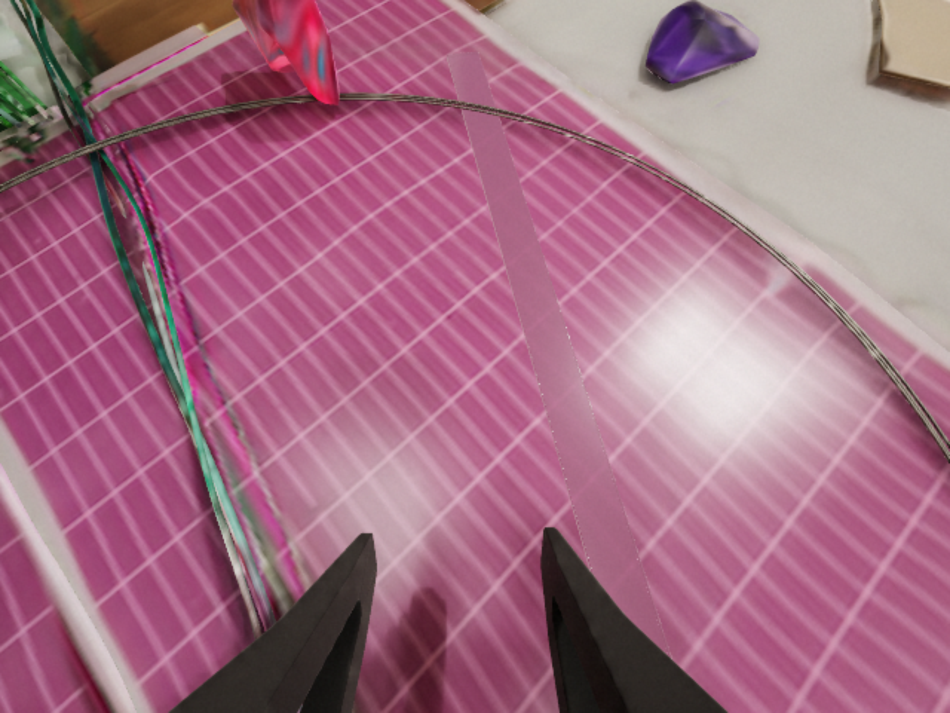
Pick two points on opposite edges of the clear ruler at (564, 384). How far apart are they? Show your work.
True span ≈ 1.9 cm
Endpoints: (540, 392), (583, 378)
Apparent span = √((583 − 540)² + (392 − 378)²) = 45 px
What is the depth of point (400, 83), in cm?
22.9
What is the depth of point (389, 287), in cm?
18.5
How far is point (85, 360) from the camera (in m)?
0.172
